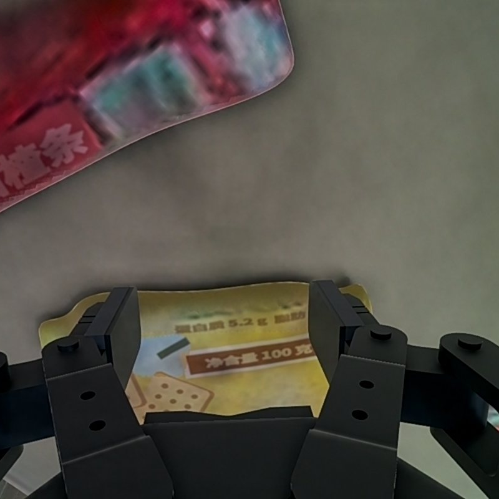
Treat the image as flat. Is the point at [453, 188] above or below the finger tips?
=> above
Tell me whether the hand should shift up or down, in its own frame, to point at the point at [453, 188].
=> up
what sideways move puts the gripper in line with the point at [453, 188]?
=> right by 0.097 m
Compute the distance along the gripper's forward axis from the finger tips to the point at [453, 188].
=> ~0.048 m
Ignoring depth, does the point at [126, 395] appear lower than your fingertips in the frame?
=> yes
